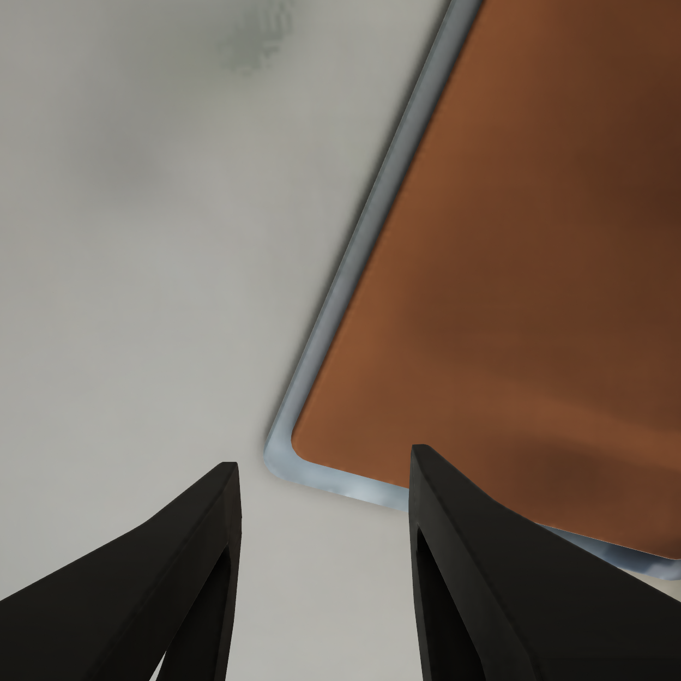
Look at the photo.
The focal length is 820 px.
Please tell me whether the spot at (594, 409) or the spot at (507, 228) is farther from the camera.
spot at (594, 409)
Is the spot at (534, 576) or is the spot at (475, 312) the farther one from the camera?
spot at (475, 312)
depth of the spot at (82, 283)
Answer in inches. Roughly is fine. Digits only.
9
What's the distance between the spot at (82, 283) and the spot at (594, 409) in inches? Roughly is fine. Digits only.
6
